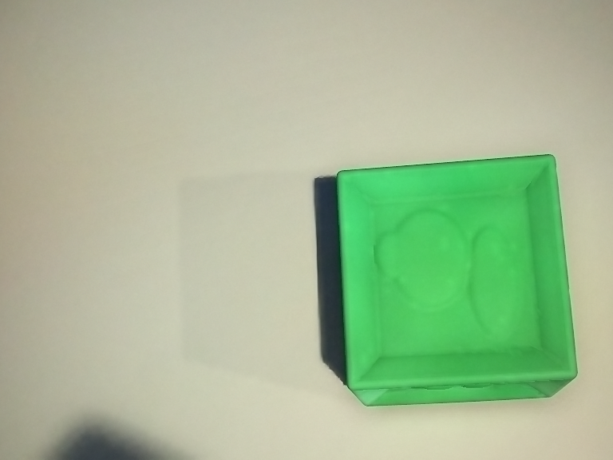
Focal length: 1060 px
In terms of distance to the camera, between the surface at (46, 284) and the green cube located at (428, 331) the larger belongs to the surface at (46, 284).
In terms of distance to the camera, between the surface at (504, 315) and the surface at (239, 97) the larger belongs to the surface at (239, 97).
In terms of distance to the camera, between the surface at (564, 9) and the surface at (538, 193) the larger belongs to the surface at (564, 9).
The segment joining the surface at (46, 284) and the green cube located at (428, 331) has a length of 12.8 cm.
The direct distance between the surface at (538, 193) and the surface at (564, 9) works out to 9.0 cm.
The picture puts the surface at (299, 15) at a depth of 33.1 cm.
